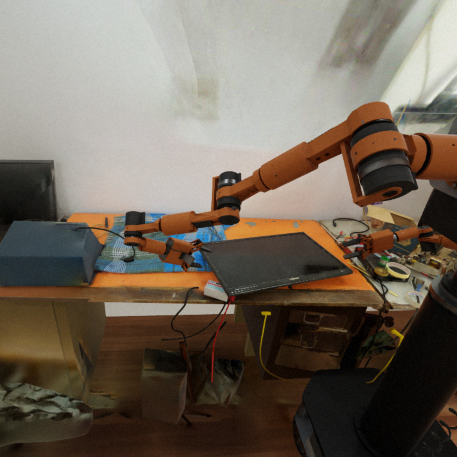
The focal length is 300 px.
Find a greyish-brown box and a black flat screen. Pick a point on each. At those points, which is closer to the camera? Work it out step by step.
Greyish-brown box: pixel (168, 394), depth ≈ 130.2 cm
Black flat screen: pixel (261, 267), depth ≈ 116.5 cm
Compare the depths: 116.5 < 130.2
Closer: black flat screen
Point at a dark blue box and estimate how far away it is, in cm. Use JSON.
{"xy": [28, 249], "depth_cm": 108.7}
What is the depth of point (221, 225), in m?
1.577
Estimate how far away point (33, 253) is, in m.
1.062
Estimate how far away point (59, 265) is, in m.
1.064
